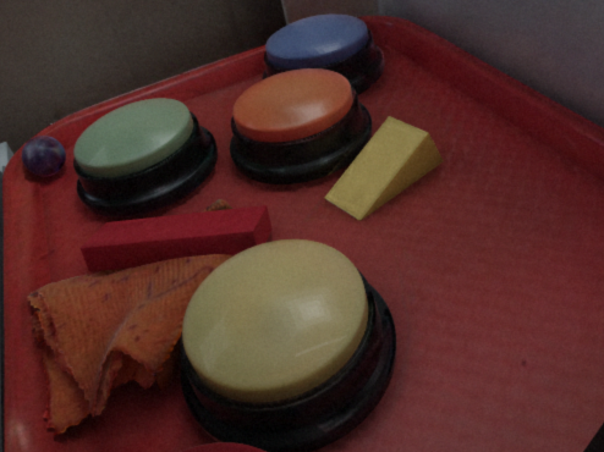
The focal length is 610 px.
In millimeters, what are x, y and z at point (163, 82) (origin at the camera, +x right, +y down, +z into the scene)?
(-102, -106, 451)

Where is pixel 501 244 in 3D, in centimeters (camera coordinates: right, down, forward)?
(9.2, 0.9, 27.7)

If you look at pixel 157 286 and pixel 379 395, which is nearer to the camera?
pixel 379 395

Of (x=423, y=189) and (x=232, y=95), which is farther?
(x=232, y=95)

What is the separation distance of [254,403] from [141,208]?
0.17m

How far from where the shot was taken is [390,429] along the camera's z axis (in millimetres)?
223

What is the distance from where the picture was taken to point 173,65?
0.51m

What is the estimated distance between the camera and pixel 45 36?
46.1 centimetres

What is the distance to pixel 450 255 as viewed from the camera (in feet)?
0.92

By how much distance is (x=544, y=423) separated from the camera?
211 mm

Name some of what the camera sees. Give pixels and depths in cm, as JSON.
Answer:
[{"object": "yellow wedge block", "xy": [386, 175], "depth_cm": 31.3}, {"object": "yellow button", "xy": [314, 360], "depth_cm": 21.0}, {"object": "purple marbled ball", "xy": [45, 153], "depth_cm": 39.3}, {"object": "light green button", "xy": [135, 137], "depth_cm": 34.5}, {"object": "red block", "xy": [182, 237], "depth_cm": 29.5}, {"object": "orange cloth", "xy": [127, 318], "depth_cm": 26.4}]

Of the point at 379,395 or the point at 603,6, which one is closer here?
the point at 379,395

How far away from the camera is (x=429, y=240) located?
289mm

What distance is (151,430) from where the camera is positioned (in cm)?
24.5

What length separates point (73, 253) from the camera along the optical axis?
34.2 centimetres

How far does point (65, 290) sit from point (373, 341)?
6.18 inches

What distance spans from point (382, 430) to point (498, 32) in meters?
0.24

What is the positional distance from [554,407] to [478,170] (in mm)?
141
